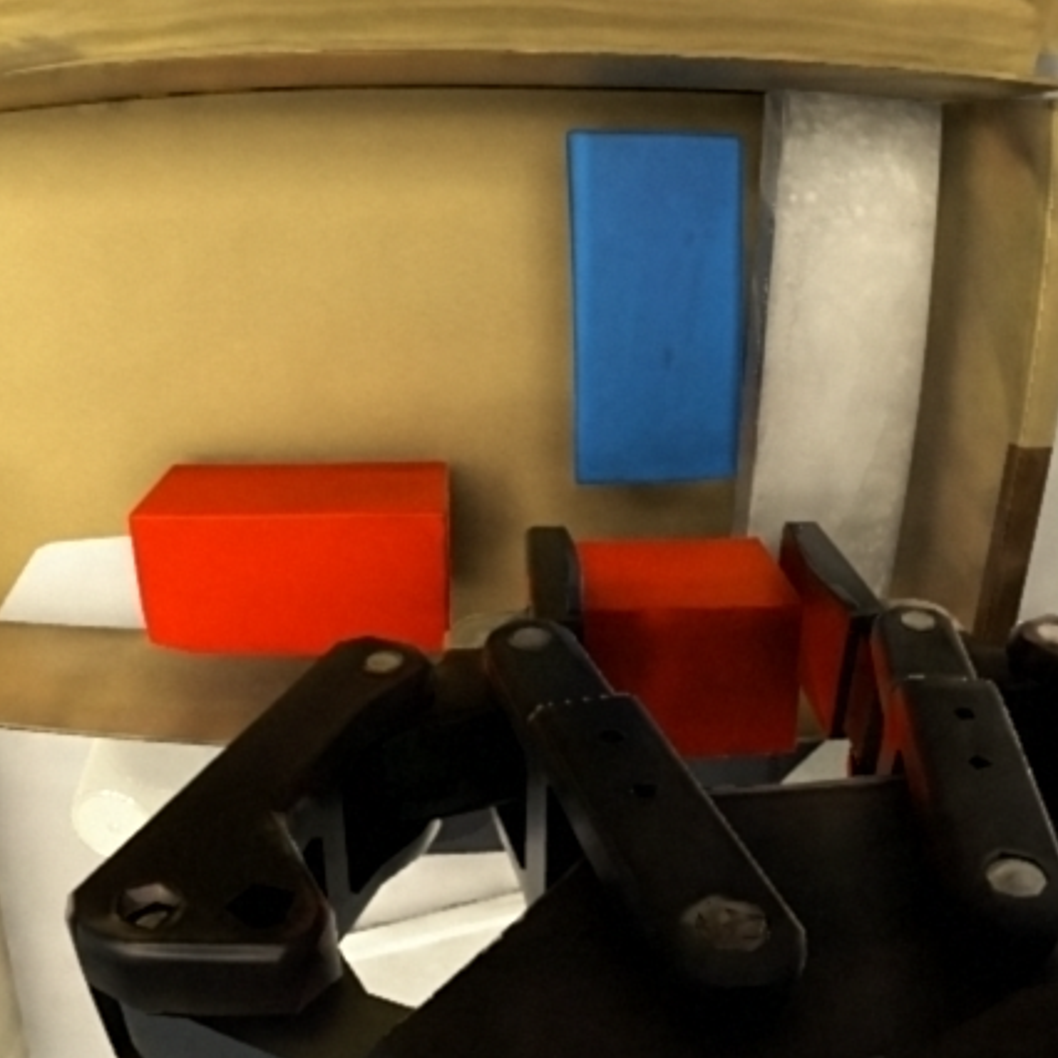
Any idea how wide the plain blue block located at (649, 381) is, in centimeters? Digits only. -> 3
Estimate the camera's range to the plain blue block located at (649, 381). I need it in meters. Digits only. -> 0.17
